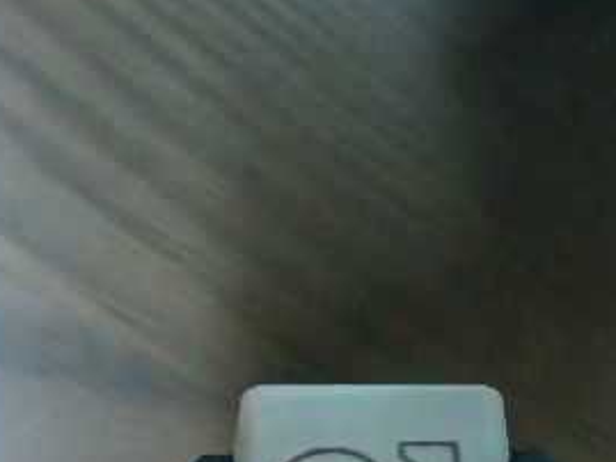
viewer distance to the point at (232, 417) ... 152 millimeters
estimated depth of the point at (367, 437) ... 91 millimeters
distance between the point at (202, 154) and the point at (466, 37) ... 54 millimeters
